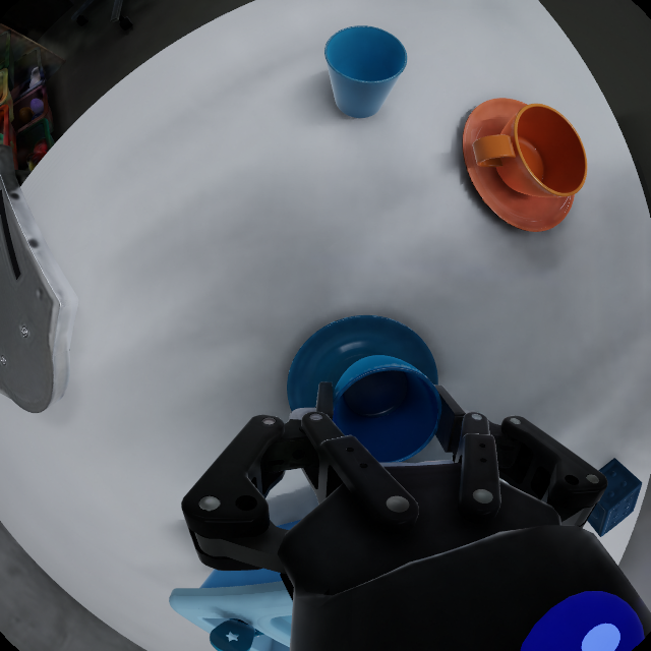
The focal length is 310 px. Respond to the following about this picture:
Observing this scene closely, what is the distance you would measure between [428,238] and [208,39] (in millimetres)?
225

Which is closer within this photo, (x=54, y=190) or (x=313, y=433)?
(x=313, y=433)

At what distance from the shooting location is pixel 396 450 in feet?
0.52

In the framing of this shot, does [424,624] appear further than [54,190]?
No

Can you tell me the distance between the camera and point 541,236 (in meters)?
0.17

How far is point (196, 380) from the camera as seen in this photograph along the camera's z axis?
20.4 centimetres

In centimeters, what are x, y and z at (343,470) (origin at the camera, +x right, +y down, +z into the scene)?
(0.5, 4.2, 8.3)

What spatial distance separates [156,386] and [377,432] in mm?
164

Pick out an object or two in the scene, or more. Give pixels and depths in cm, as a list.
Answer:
- small blue cup (359, 61): 13.5 cm
- orange toy mug (553, 155): 14.4 cm

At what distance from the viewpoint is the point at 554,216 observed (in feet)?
0.54

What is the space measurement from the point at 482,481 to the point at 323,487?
0.176 feet

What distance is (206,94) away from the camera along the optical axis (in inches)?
6.31

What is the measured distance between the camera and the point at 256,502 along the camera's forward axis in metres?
0.07

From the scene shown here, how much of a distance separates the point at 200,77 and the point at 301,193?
0.12 m

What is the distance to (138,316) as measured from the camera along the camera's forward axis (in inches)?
7.69

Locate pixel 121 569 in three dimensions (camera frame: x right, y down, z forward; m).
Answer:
(-0.299, 0.357, 0.279)

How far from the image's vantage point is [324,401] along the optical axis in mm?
139

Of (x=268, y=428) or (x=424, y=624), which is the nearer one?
(x=424, y=624)
